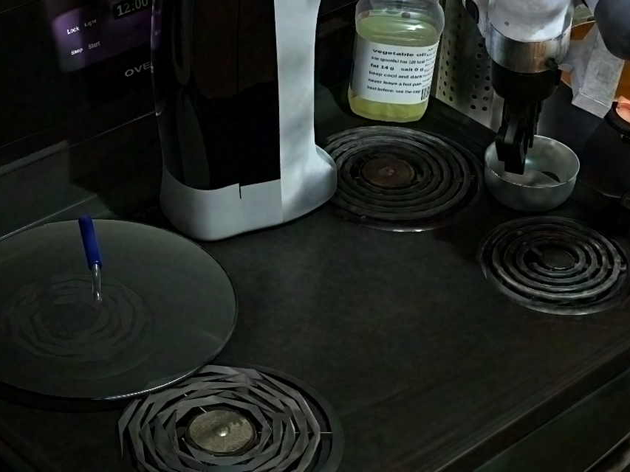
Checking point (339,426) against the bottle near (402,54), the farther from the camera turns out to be the bottle near (402,54).
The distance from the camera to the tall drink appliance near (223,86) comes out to 1.99 m.
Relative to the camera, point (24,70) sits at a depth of 1.98 m.
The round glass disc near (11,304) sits 1.91 m from the camera.
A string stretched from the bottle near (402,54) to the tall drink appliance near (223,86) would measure 0.32 m.
